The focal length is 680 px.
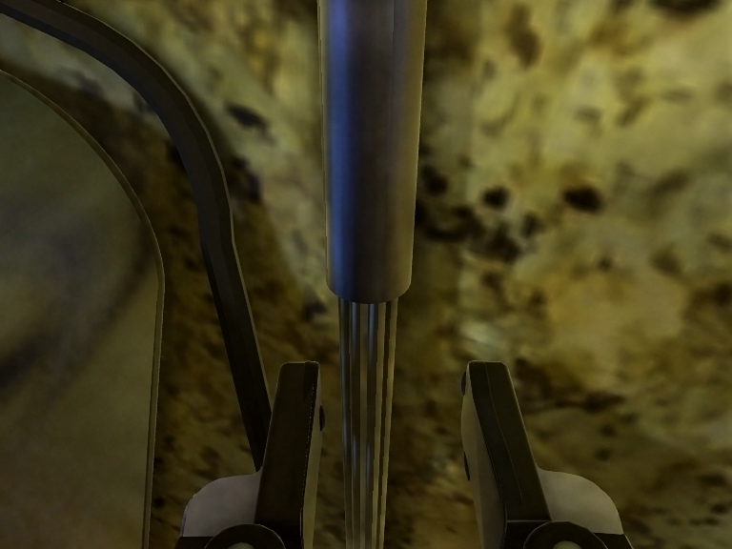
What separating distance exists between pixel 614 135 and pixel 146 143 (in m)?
0.10

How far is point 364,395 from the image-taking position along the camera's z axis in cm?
14.8

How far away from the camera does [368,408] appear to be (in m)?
0.15

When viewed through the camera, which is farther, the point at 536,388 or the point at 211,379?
the point at 211,379

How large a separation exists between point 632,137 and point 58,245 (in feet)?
0.33

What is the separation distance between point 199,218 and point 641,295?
92 mm

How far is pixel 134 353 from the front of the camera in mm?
149

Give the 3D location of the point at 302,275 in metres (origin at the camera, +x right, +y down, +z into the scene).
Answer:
(-0.015, 0.000, 0.160)

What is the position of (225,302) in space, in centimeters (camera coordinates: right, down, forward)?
(-3.0, 0.6, 14.7)

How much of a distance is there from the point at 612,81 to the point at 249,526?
90 millimetres

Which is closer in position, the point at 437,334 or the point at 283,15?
the point at 283,15

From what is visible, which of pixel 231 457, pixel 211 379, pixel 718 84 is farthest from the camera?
pixel 231 457

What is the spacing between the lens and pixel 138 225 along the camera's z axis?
0.448 ft

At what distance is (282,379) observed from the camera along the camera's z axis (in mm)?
125

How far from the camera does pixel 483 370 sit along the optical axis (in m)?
0.13

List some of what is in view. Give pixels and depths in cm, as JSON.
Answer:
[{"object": "utensil", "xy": [354, 127], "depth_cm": 10.9}]

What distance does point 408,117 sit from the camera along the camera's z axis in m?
0.11

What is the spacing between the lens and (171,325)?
187 mm
